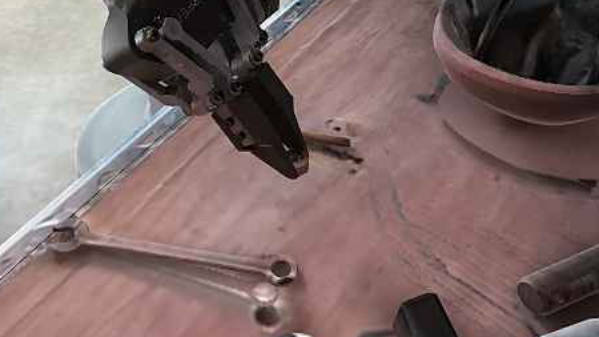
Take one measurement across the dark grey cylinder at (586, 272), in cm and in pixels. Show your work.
Real size ~ 2.1 cm
Edges: (577, 253), (595, 292)
Size in pixels = sqrt((595 - 577)**2 + (292 - 253)**2) = 43 px
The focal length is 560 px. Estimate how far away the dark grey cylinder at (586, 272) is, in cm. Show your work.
Depth = focal length * real size / size in pixels = 560 * 2.1 / 43 = 27.3 cm
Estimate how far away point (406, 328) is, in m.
0.265
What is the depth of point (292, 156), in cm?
31.7
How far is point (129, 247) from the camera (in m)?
0.320
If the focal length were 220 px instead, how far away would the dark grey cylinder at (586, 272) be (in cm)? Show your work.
Depth = focal length * real size / size in pixels = 220 * 2.1 / 43 = 10.7 cm
